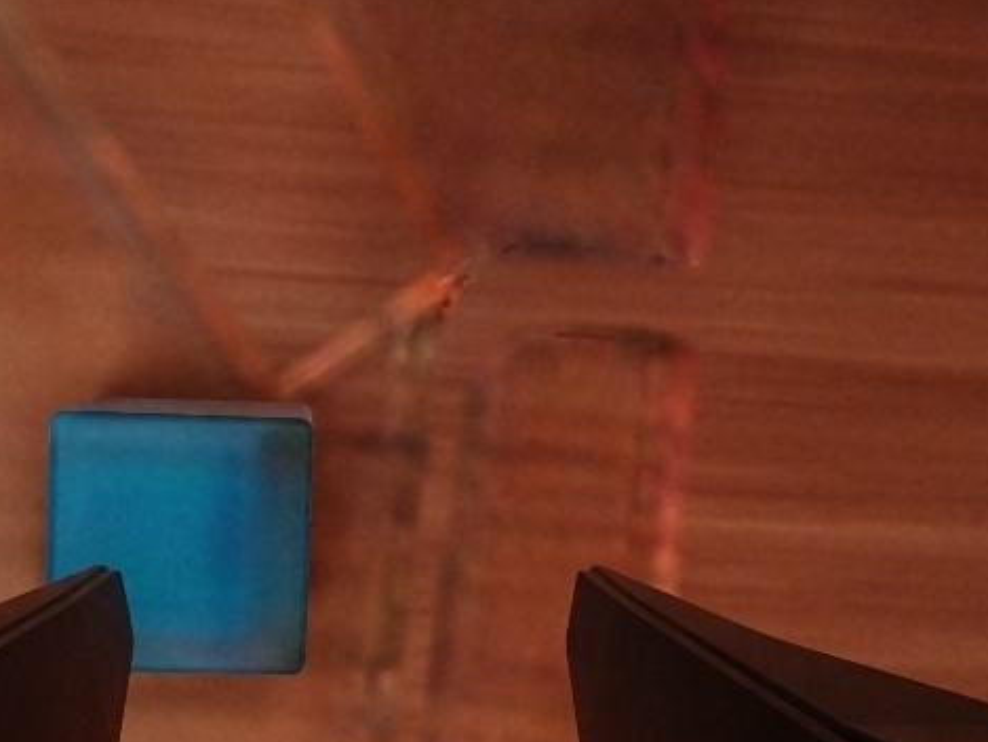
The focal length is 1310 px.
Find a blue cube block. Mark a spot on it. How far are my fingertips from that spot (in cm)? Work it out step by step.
Where the fingertips would meet: at (350, 601), depth ≈ 12.7 cm
Blue cube block: at (190, 490), depth ≈ 15.4 cm
Ahead = object depth − fingertip depth = 15.4 − 12.7 = 2.7 cm
Right of the fingertips ≈ -1.9 cm
Down from the fingertips ≈ -0.9 cm
Total distance = √(ahead² + right² + down²) = √(2.7² + (-1.9)² + (-0.9)²) = 3.4 cm
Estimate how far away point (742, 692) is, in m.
0.075
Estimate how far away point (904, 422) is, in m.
0.190
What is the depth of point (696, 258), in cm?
18.6
